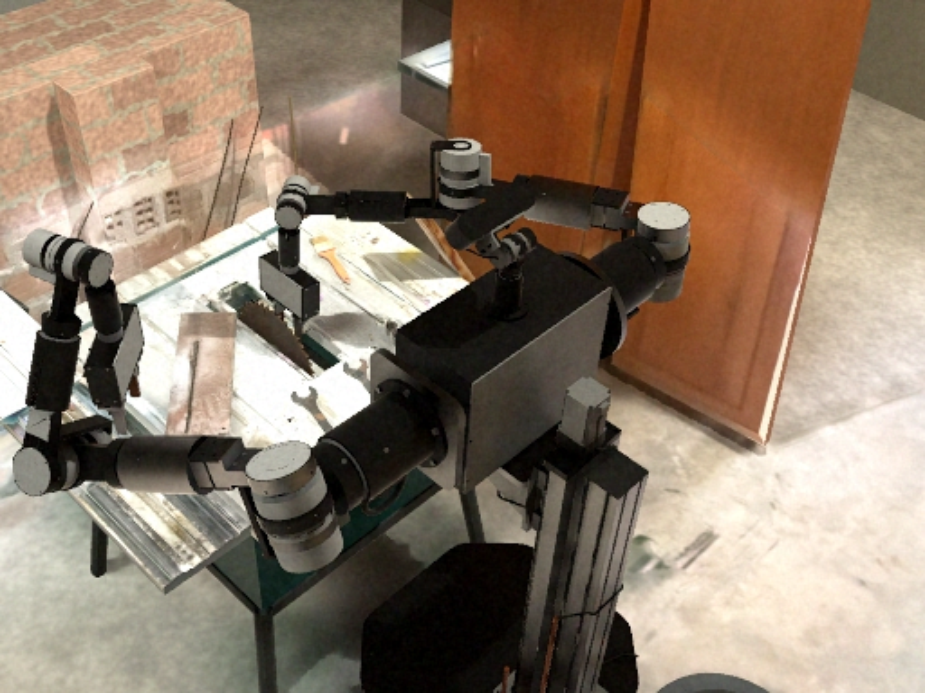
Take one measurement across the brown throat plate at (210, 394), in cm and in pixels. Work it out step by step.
Real size ≈ 11.9 cm
Edges: (173, 371), (233, 375)
Size in pixels = √((233 - 173)² + (375 - 371)²) = 60 px
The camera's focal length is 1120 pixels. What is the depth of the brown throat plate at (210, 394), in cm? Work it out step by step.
Distance from the camera = focal length × real size / size in pixels = 1120 × 11.9 / 60 = 222.1 cm
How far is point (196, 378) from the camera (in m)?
2.226
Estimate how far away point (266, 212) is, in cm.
265.4
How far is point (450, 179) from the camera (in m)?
2.114
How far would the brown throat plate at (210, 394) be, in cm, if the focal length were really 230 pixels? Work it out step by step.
Distance from the camera = focal length × real size / size in pixels = 230 × 11.9 / 60 = 45.6 cm
